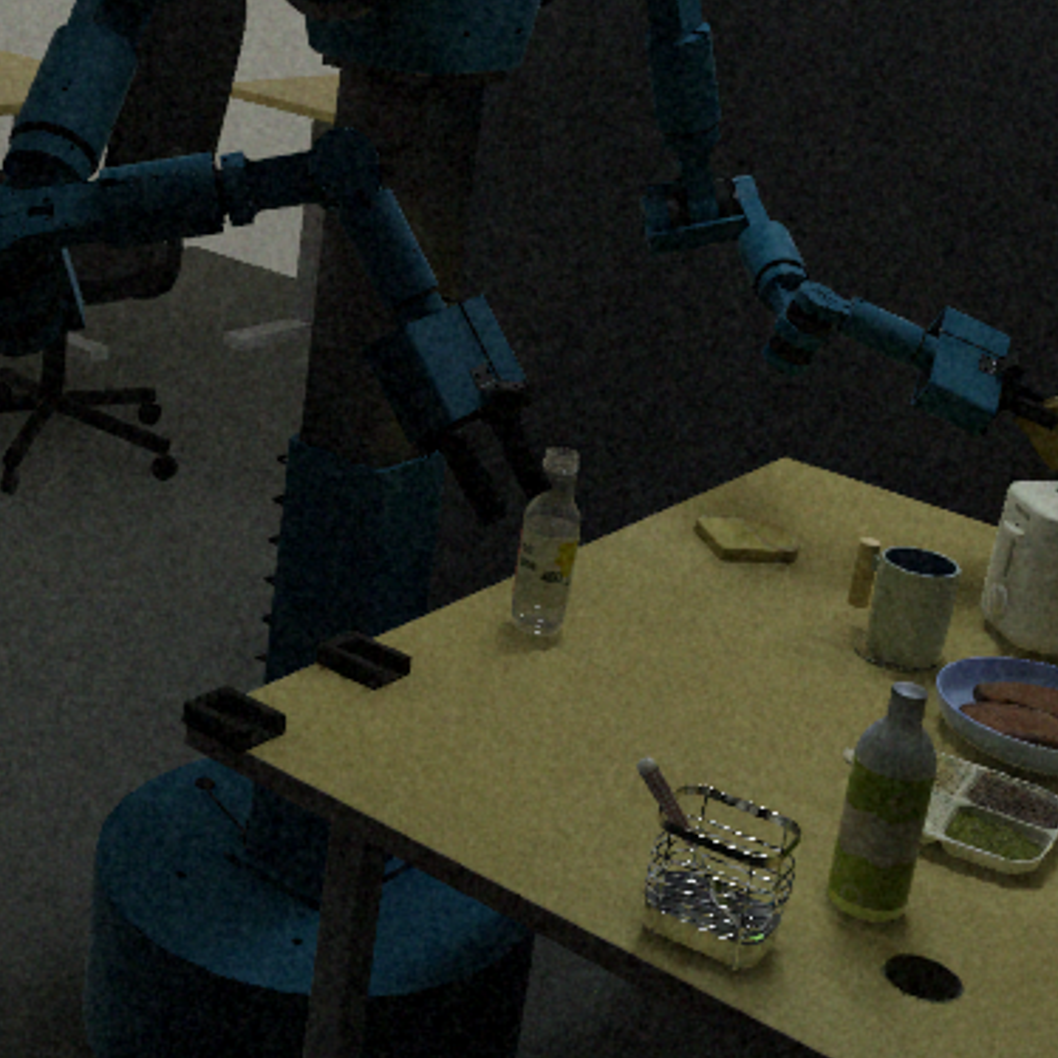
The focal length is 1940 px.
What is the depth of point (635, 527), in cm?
236.3
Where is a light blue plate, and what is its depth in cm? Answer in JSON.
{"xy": [1014, 753], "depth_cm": 184.4}
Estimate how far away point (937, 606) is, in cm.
202.7
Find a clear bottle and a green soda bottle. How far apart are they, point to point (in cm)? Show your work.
Clear bottle: at (544, 524), depth ≈ 199.1 cm
Green soda bottle: at (895, 785), depth ≈ 153.2 cm
Offset in the image plane ≈ 28.7 cm
Depth offset = 199.1 − 153.2 = 45.9 cm
Distance = √(offset in the image plane² + depth offset²) = √(28.7² + 45.9²) = 54.1 cm
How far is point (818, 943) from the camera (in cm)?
153.4
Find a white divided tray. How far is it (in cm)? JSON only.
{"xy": [1028, 813], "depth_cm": 173.9}
